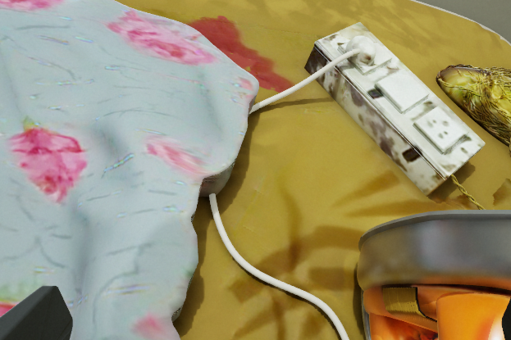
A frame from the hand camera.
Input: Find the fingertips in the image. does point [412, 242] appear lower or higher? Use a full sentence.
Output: Point [412, 242] is higher in the image.
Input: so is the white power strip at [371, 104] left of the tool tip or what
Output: No
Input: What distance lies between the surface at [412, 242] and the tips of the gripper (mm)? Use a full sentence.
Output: Distance from the claw tips to the surface at [412, 242] is estimated at 211 mm.
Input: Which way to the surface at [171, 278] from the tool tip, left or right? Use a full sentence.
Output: To bring the tool in line with the surface at [171, 278], nudge it left.
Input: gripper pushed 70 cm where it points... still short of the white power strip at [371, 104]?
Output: No
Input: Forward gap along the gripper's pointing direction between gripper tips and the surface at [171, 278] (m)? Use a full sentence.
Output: The approach-axis offset between the TCP and the surface at [171, 278] is 0.156 m.
